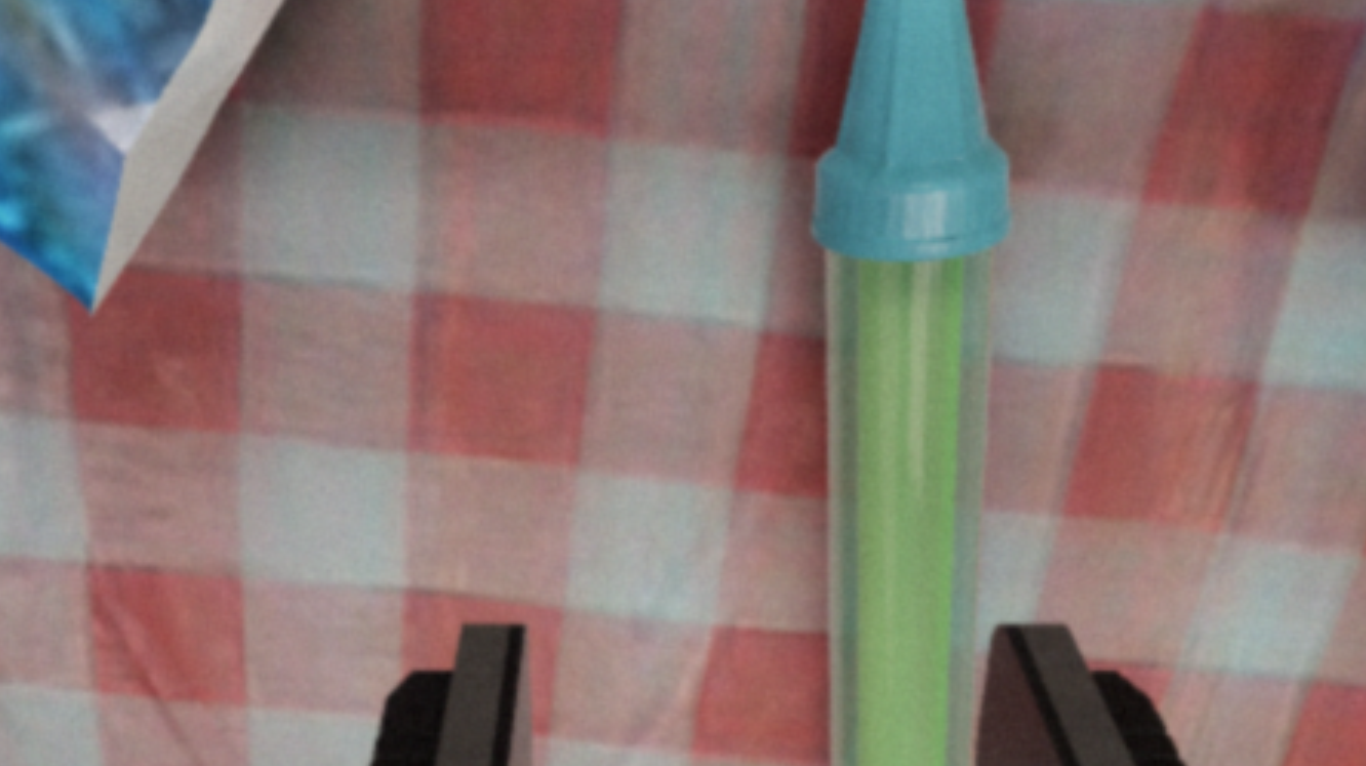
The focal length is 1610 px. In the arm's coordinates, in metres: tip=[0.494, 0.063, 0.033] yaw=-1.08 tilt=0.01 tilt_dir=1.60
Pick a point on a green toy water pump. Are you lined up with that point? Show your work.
Green toy water pump: at (890, 629)
Spot straight below the gripper: (712, 291)
Gap right in the picture ≈ 0.033 m
Gap up in the picture ≈ -0.051 m
Picture right, in the arm's axes = (cos(yaw), sin(yaw)) = (cos(-1.08), sin(-1.08)) = (0.471, -0.882)
Picture up, in the arm's axes = (-sin(yaw), cos(yaw)) = (0.882, 0.471)
Move = gap right × picture right + gap up × picture up = 0.033 × (0.471, -0.882) + (-0.051) × (0.882, 0.471) = (-0.029, -0.053) m
Goal = tip + move = (0.494, 0.063) + (-0.029, -0.053) = (0.465, 0.010) m
Length of the move = √((-0.029)² + (-0.053)²) = 0.060 m
Lined up (within 0.02 m)? 0.060 ≥ 0.02, so no
